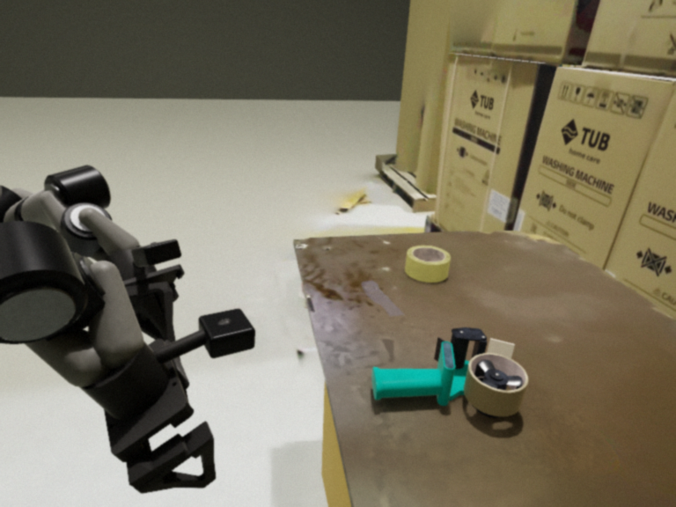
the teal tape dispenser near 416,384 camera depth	0.66m.
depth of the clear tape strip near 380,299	0.94m.
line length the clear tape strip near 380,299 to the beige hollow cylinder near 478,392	0.34m.
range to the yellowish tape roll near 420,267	1.01m.
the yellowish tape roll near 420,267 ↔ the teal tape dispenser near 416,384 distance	0.39m.
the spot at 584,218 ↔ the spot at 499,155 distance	0.66m.
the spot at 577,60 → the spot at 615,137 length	0.46m.
